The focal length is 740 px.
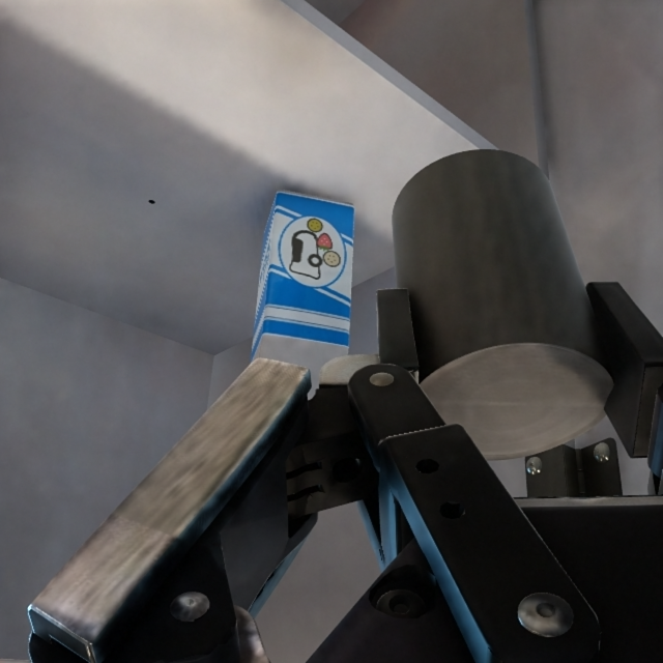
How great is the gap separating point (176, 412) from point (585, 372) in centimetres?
38.4

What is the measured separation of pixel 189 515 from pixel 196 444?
0.55 inches

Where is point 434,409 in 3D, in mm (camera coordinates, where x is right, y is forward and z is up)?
(16, 117, -12)

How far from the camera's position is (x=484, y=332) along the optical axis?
142 mm

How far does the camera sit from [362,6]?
0.535 m

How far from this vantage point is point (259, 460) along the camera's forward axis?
0.106 m

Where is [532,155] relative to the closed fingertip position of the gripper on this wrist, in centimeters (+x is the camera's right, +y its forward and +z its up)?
(5.9, 18.2, 8.1)

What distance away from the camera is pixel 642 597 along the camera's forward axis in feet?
0.275

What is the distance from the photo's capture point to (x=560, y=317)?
0.472ft

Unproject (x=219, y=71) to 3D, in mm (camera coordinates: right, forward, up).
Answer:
(-43, 283, 100)

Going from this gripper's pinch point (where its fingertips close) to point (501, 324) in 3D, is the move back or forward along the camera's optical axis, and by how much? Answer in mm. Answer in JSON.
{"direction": "back", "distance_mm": 30}

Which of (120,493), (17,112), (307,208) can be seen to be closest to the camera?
(17,112)

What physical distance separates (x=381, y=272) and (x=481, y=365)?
27.1 centimetres

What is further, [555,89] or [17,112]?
[555,89]

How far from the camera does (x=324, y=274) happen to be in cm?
33.1

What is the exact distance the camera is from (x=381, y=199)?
0.352 meters

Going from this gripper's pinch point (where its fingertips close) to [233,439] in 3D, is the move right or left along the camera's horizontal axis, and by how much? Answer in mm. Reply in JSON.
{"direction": "left", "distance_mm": 51}

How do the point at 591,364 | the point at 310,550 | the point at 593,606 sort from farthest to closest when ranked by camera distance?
the point at 310,550, the point at 591,364, the point at 593,606

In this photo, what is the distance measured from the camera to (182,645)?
3.14 inches

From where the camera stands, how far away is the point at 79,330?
465 millimetres

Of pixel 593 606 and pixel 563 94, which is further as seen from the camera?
pixel 563 94

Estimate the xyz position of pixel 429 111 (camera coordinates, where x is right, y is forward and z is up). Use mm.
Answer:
(40, 297, 89)

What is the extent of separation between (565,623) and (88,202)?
33.9 centimetres

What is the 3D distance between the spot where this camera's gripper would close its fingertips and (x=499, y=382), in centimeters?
2.6

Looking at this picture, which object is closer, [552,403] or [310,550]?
[552,403]

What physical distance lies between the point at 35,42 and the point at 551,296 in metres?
0.224

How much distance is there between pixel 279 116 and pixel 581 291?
0.184 metres
